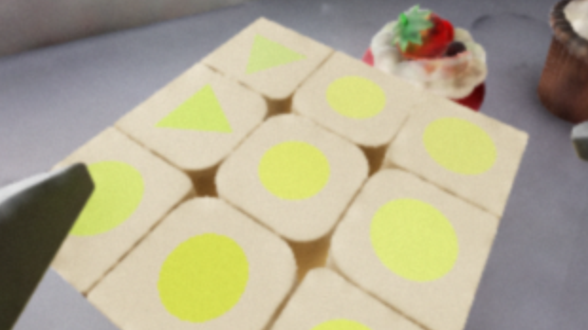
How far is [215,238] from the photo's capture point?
81 millimetres

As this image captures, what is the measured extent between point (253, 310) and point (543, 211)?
171 millimetres

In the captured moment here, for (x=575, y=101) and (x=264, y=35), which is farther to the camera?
(x=575, y=101)

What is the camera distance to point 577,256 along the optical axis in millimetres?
174

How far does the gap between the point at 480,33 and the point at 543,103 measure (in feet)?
0.24

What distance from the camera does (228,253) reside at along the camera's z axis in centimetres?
7.9

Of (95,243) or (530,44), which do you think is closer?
(95,243)

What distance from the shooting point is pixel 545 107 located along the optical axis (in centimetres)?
22.7

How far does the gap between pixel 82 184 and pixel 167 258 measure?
3.1 cm

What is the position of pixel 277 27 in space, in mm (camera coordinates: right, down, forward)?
(-5, -44, 123)

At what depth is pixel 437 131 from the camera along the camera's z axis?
0.10 meters

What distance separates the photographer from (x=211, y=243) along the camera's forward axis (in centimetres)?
8.0

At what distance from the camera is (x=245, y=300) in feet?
0.24

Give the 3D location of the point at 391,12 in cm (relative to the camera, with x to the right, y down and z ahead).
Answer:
(7.4, -11.5, 28.3)

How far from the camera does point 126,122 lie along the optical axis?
0.10 metres

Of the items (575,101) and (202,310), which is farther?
(575,101)

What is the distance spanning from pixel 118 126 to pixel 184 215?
31 millimetres
